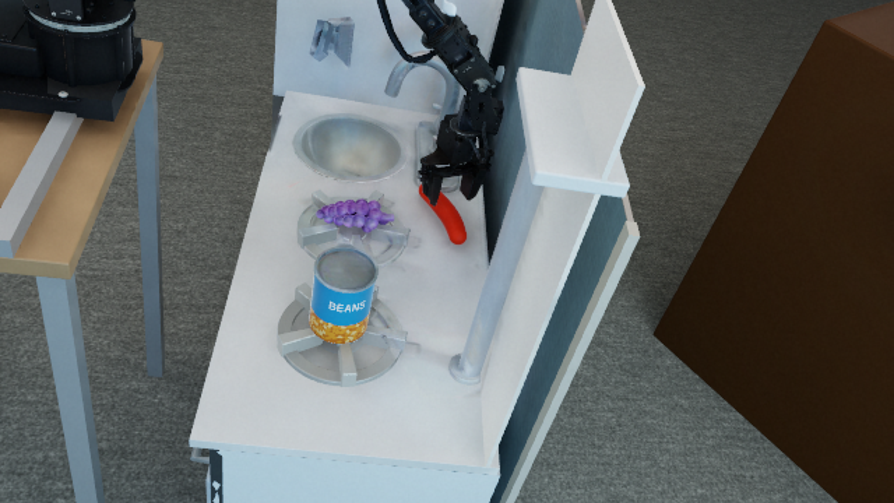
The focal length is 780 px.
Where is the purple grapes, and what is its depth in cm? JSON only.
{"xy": [344, 215], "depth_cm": 92.6}
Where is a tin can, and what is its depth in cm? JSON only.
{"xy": [330, 317], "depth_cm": 76.9}
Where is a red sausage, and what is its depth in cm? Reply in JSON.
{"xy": [443, 213], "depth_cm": 98.0}
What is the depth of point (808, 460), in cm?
143.3
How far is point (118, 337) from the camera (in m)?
1.383
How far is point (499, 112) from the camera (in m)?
0.890
